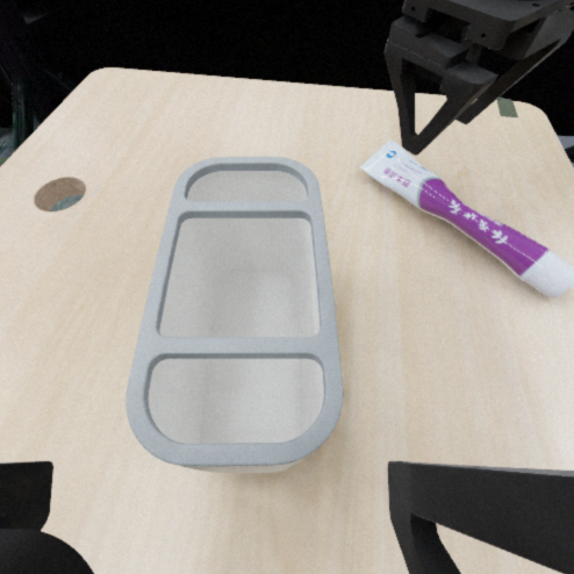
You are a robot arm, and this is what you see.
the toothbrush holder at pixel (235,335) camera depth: 25.3 centimeters
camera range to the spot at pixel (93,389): 23.1 centimeters
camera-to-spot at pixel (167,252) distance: 15.3 centimeters
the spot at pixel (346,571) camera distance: 19.2 centimeters
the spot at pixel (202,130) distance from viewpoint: 38.2 centimeters
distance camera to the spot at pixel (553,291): 26.6 centimeters
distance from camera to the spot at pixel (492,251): 28.6 centimeters
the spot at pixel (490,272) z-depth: 29.3 centimeters
